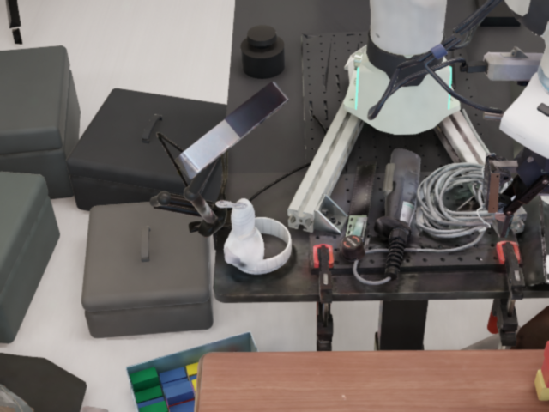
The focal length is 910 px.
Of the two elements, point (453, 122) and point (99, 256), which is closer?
point (453, 122)

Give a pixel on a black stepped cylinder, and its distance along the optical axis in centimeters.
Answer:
(264, 39), 161.8 centimeters

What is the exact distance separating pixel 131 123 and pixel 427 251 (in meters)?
1.363

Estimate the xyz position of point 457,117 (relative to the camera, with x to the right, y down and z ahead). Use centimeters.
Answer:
(29.8, -14.4, 147.5)

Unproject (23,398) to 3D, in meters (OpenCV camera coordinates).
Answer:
(-0.559, 0.429, 2.023)

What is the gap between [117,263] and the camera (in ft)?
7.129

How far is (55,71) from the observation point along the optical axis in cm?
256.1

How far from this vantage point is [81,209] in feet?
8.237

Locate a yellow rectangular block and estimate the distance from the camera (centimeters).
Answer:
(540,386), 115.1 centimeters

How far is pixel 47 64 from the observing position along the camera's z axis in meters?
2.586

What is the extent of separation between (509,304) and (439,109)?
0.337 meters

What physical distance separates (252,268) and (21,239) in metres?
1.050

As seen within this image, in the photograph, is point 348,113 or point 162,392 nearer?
point 348,113

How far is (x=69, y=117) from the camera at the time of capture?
2580 millimetres

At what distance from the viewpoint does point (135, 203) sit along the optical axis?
232.2 centimetres

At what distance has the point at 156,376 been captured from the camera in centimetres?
204.3

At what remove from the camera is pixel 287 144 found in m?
1.522

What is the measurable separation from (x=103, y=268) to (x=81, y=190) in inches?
14.42

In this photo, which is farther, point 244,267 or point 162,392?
point 162,392
